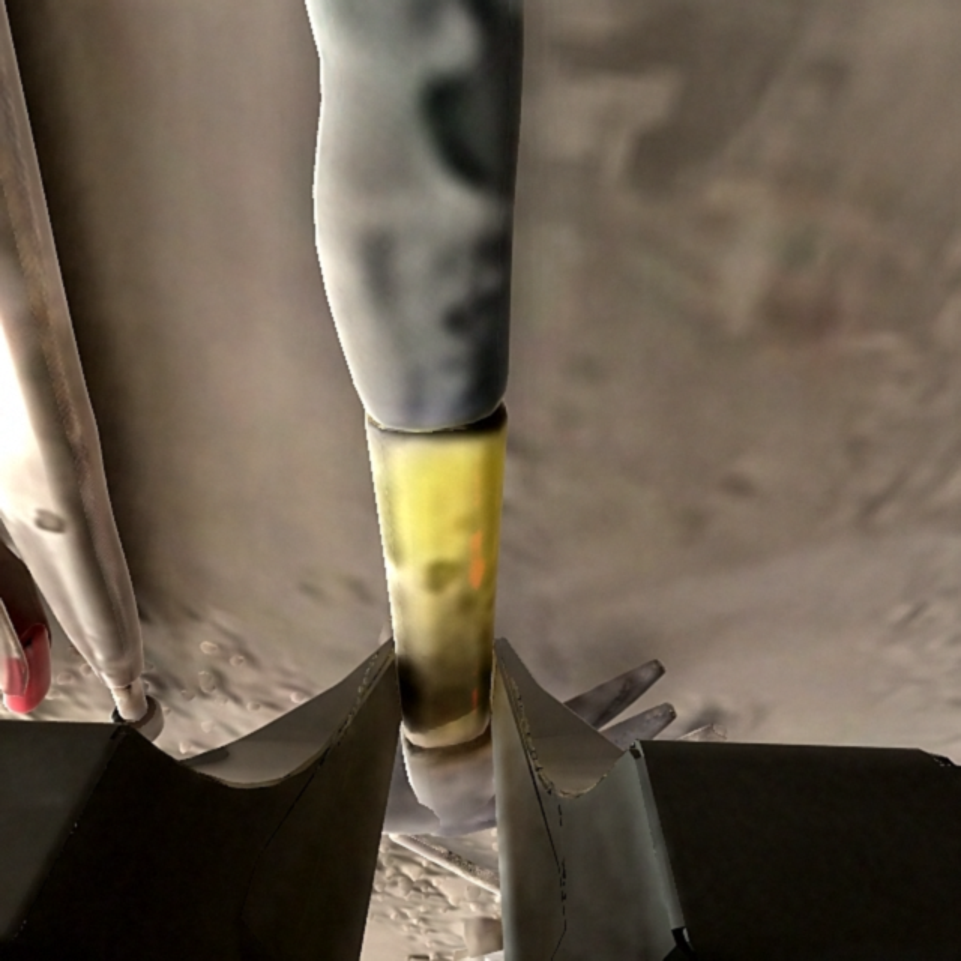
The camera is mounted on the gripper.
* **the thin pale stick near 434,852 left/right from fingers:** Left 1.1 cm
* **remaining stroke from the gripper tips to the thin pale stick near 434,852:** 0.7 cm
